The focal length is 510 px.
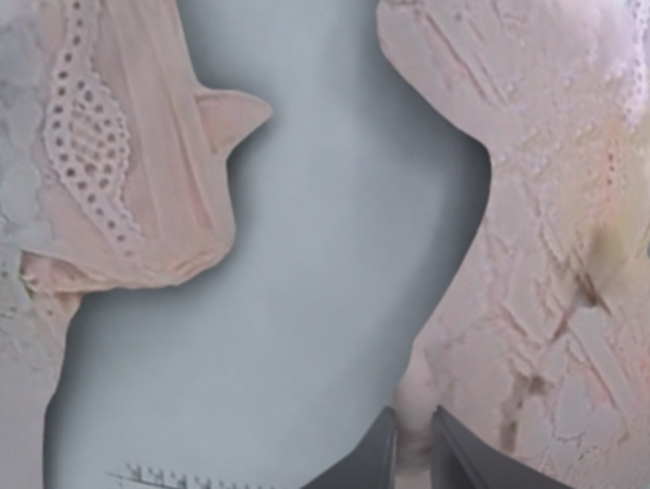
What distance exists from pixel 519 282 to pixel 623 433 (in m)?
0.07

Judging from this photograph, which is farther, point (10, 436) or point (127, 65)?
point (10, 436)

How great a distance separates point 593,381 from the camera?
14.1 centimetres

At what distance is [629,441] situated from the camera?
145mm

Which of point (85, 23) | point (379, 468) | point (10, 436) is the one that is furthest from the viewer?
point (10, 436)

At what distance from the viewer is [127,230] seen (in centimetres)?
15.2

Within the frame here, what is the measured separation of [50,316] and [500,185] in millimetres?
152

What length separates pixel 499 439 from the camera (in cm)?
13.3

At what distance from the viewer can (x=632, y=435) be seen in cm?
14.4

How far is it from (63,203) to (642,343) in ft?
0.63

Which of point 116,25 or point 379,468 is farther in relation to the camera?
point 116,25

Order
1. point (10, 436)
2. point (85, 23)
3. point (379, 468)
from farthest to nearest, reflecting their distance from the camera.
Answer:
point (10, 436) → point (85, 23) → point (379, 468)

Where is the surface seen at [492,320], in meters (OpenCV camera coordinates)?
(0.044, 0.020, 0.128)

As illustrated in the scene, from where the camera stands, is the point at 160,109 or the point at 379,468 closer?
the point at 379,468

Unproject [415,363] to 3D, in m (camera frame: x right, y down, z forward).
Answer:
(0.020, 0.027, 0.111)

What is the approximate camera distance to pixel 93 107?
0.14 meters

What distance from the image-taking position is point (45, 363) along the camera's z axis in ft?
0.55

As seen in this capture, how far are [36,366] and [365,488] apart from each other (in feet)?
0.52

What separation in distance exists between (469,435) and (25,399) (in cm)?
17.3

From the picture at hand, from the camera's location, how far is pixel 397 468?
0.11 metres

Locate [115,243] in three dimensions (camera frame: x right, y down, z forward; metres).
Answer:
(-0.067, 0.000, 0.152)

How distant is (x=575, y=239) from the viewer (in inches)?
5.43
